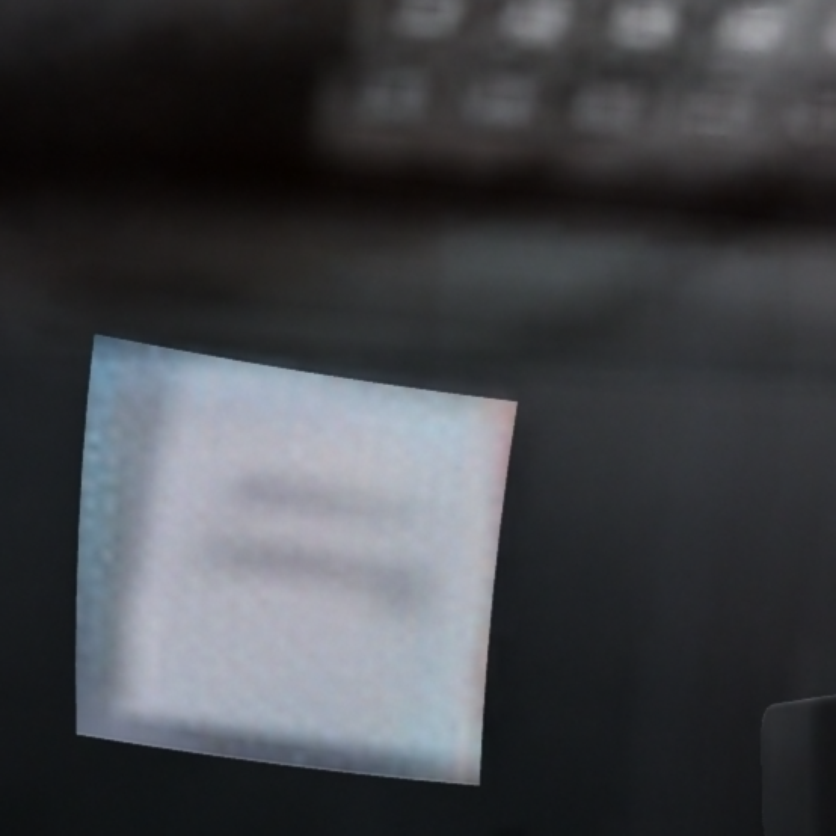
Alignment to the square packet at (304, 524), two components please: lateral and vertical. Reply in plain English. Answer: The end effector points straight at the square packet at (304, 524) after shifting 0.3 inches left and 0.4 inches up.
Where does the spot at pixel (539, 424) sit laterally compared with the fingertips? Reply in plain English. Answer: In the left-right direction, the spot at pixel (539, 424) is displaced from the claw by 0.8 inches right.
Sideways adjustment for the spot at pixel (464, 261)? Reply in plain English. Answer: The lateral offset of the spot at pixel (464, 261) from the gripper fingertips is 0.5 inches right.
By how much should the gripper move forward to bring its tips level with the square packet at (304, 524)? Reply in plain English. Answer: The fingertips would come level with the square packet at (304, 524) after a forward move of 1.9 inches.
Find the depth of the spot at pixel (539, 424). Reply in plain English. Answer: The spot at pixel (539, 424) lies at roughly 6.3 inches from the camera.
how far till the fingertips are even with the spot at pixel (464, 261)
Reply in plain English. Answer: Only counting the approach direction, the spot at pixel (464, 261) is forward of the fingertip plane by 2.0 inches.
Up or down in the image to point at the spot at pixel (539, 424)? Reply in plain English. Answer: From the wrist cam's viewpoint, getting the tool on the spot at pixel (539, 424) means going up.
